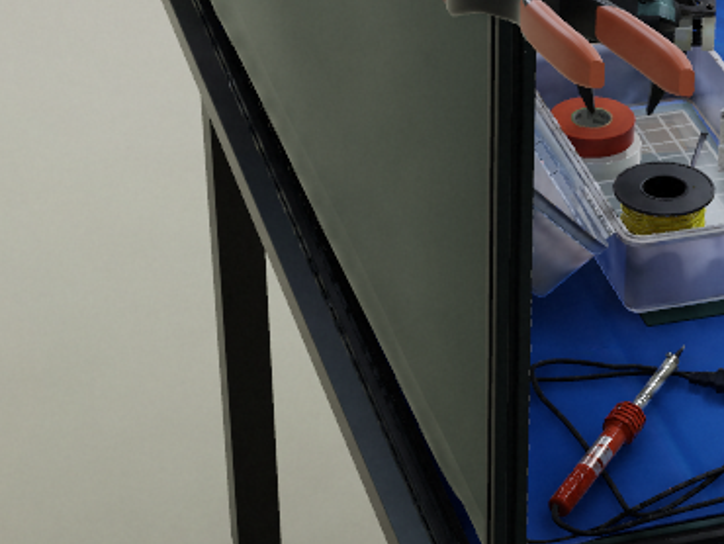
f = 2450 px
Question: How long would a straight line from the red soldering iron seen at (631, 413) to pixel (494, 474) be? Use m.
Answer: Straight line: 0.41 metres.

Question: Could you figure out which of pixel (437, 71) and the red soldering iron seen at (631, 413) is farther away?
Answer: The red soldering iron seen at (631, 413) is further away.

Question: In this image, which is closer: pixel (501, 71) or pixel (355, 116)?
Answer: Should be pixel (501, 71).

